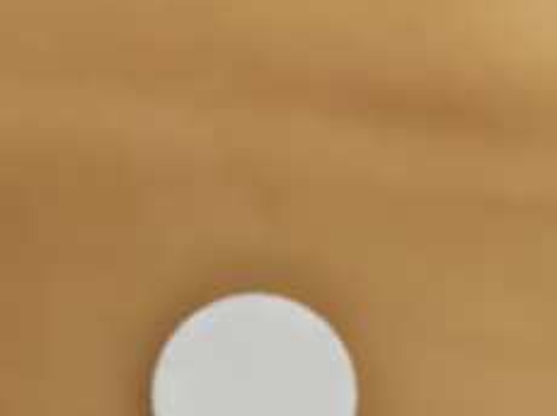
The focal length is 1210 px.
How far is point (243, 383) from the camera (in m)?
0.17
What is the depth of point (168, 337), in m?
0.17
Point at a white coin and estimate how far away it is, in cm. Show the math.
Pixel: (272, 368)
Edge pixels: (153, 395), (355, 395)
Size in pixels = 355 - 153 = 202 px
Physical size ≈ 2.8 cm
Distance from the camera = focal length * physical size / size in pixels = 1210 * 2.8 / 202 = 16.8 cm
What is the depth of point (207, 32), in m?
0.17
